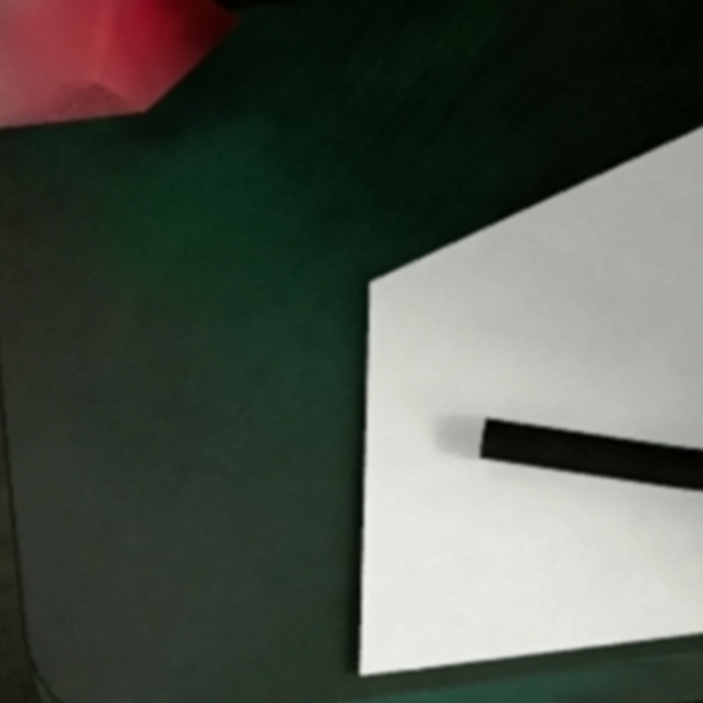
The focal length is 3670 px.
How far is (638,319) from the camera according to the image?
649mm

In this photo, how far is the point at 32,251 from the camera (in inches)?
26.15

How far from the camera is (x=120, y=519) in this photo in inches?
25.16

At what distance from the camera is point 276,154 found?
67.1cm

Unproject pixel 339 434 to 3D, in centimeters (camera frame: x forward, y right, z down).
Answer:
(64.4, -0.2, 1.5)

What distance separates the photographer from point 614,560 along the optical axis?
24.73 inches

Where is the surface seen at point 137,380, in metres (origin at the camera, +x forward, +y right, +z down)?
(0.651, -0.038, 0.005)

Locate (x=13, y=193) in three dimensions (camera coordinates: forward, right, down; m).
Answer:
(0.670, -0.062, -0.029)

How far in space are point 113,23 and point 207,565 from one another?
0.10 meters

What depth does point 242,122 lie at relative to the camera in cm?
67.4

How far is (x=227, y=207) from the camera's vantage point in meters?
0.67

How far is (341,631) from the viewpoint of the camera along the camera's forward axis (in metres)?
0.63

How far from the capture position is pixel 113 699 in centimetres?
62.4
